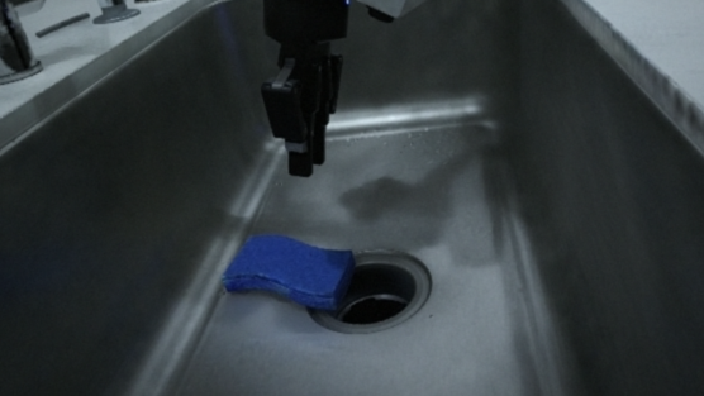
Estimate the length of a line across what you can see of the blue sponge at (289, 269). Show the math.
True size: about 11.8 cm
Edges: (233, 259), (350, 281)
Apparent size = sqrt((350 - 233)^2 + (281 - 259)^2) = 119 px
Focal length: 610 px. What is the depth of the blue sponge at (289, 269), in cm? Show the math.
Distance = focal length * true size / apparent size = 610 * 11.8 / 119 = 60.5 cm
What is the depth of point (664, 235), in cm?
30.6
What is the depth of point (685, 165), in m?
0.275
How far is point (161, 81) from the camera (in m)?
0.635
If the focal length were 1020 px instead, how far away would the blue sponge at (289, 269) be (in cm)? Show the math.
Distance = focal length * true size / apparent size = 1020 * 11.8 / 119 = 101.1 cm
